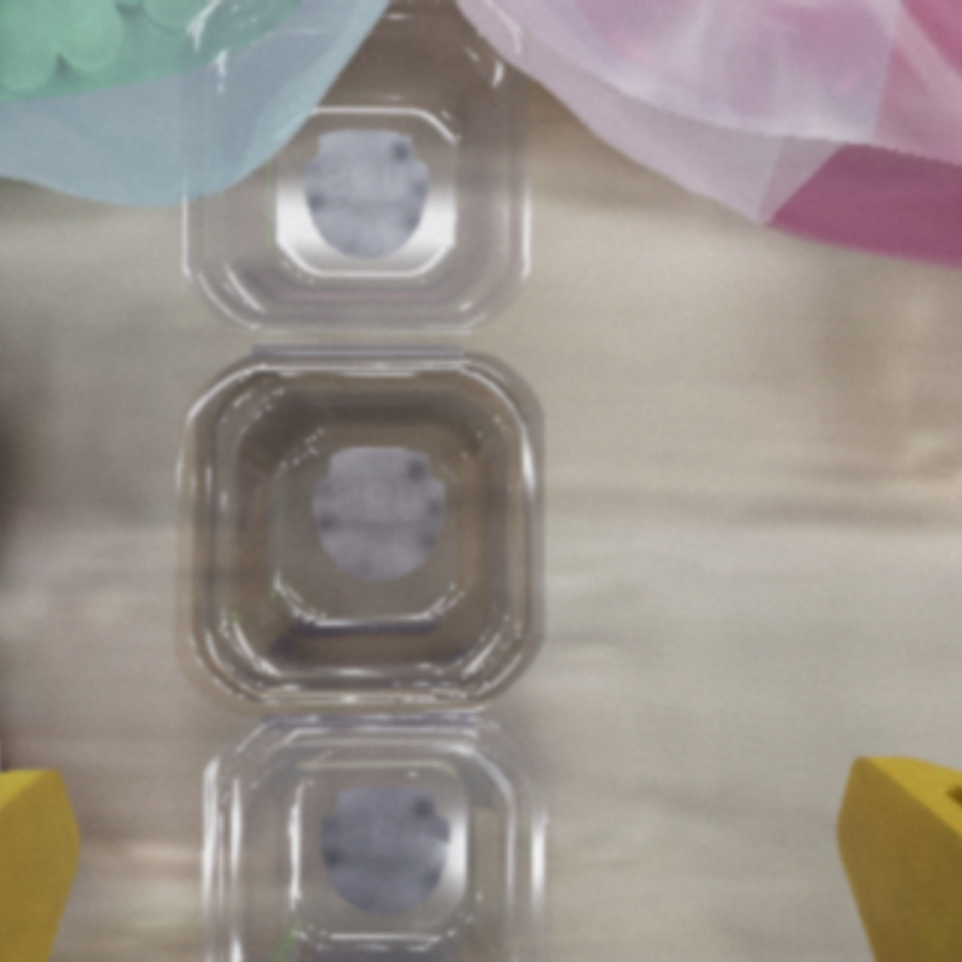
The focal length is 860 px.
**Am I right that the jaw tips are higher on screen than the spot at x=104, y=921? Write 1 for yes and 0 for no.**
1

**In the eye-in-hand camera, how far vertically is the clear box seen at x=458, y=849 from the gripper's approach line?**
4.3 inches down

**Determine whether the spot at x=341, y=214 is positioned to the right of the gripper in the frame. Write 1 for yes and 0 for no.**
0

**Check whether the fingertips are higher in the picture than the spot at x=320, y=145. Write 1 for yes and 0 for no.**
0

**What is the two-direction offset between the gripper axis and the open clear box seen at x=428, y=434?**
0.3 inches left, 0.5 inches down

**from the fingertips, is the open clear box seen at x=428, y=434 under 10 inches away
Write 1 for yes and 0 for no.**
1

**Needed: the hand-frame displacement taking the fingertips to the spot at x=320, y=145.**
1.3 inches left, 1.9 inches up, 6.6 inches forward

